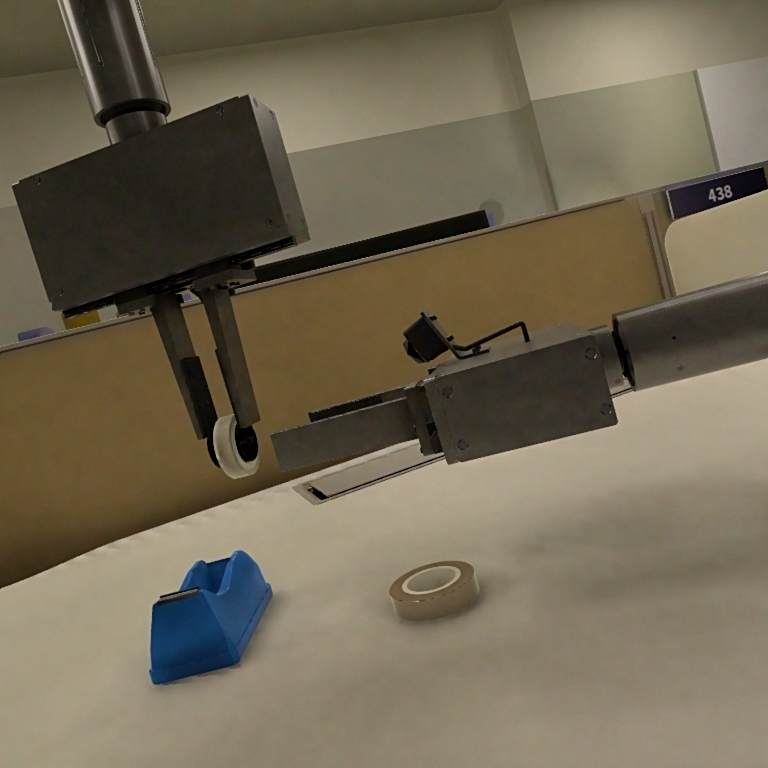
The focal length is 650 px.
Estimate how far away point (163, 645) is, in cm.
38.0
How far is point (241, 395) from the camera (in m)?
0.411
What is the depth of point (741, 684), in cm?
24.3
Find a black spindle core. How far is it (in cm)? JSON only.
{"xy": [247, 453], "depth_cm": 42.2}
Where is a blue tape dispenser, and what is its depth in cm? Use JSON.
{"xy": [212, 622], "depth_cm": 37.9}
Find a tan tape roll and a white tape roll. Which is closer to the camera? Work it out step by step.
Tan tape roll: pixel (452, 590), depth: about 36.4 cm
White tape roll: pixel (221, 436), depth: about 40.5 cm
Compare the depths: 36.4 < 40.5
Closer to the camera: tan tape roll
